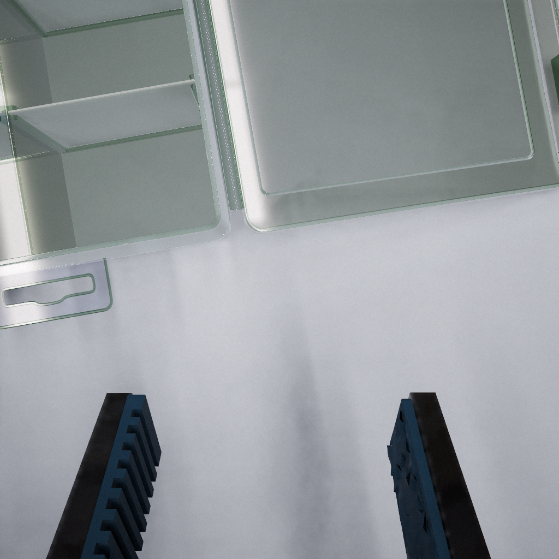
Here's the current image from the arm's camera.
Q: Of the divider at pixel <152, 114> and the surface at <74, 553>, which is a longer way from the camera?
A: the divider at pixel <152, 114>
Q: From the camera's point of view, is the surface at <403, 491> or the surface at <87, 525> farther away?
A: the surface at <403, 491>
Q: What depth would a depth sensor at the camera report for the surface at <87, 455>? Answer in m. Roughly is fine.
A: about 0.10m
Q: How far into the scene is the surface at <109, 528>, counting from the camera? Answer in m. Roughly is fine.
A: about 0.09m
Q: Estimate the camera's range to the surface at <56, 545>. Answer in m. Roughly is fine.
A: about 0.09m
Q: Next, the distance between the surface at <403, 491> and the divider at pixel <152, 114>. Answer in m. Roughly is fine.
A: about 0.15m
